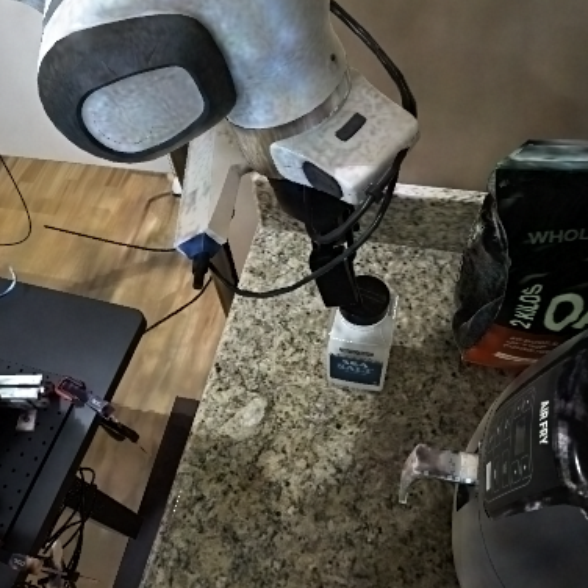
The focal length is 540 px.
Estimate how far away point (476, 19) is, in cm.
52.0
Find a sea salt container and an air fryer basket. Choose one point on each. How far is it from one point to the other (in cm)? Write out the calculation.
Sea salt container: pixel (349, 357), depth ≈ 63.0 cm
Air fryer basket: pixel (438, 462), depth ≈ 48.8 cm
Gap in the image plane ≈ 10.8 cm
Depth gap = 63.0 − 48.8 = 14.2 cm
Total distance = √(gap in the image plane² + depth gap²) = √(10.8² + 14.2²) = 17.8 cm
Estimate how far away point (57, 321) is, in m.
0.950
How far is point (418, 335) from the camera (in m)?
0.733
